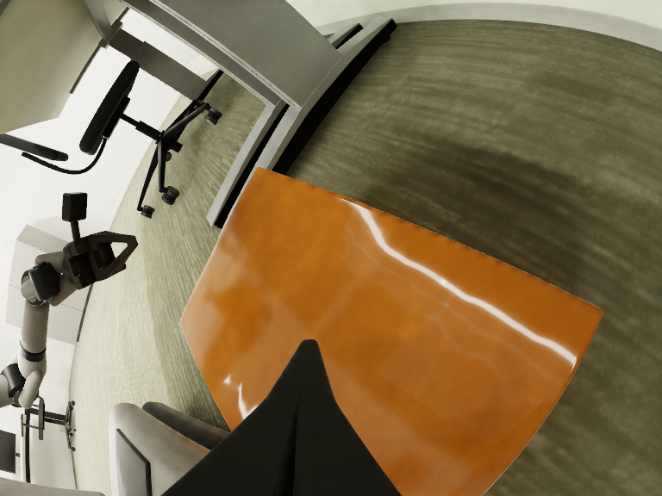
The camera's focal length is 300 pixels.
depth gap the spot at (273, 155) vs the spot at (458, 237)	22.7 centimetres.
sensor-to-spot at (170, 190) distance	107.8 centimetres.
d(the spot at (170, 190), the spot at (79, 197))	82.1 centimetres.
